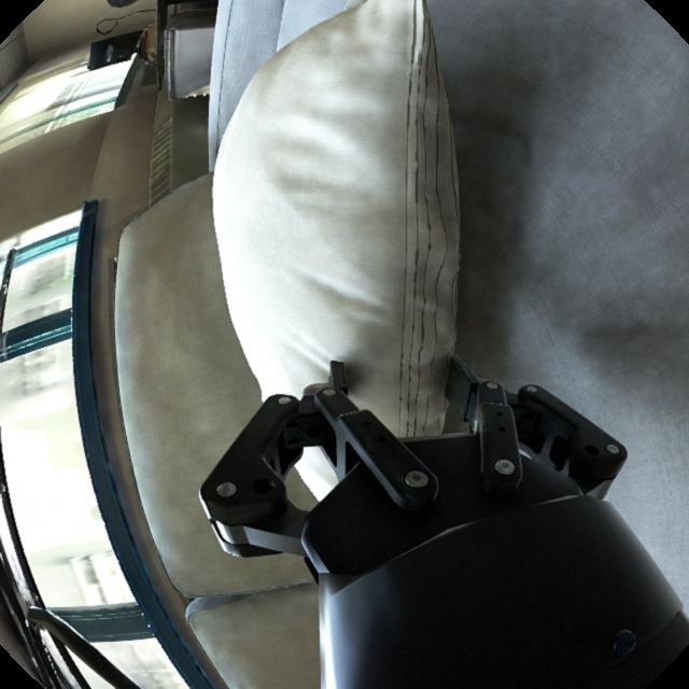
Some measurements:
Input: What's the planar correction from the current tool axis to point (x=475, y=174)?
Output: 1.9 inches to the right and 4.4 inches up, roughly.
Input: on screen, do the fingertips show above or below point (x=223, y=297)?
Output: The fingertips appear below point (x=223, y=297) in the camera image.
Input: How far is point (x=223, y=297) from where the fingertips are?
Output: approx 16.9 inches
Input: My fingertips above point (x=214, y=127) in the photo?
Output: No.
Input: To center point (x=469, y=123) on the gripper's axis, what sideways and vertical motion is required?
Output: Adjust 1.8 inches to the right and 5.6 inches up.
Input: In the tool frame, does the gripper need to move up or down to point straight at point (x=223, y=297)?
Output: To aim directly at point (x=223, y=297), the end effector must shift, in its own frame, down.
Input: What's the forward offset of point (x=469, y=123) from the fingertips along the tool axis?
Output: Roughly 0.7 inches ahead of the tips.
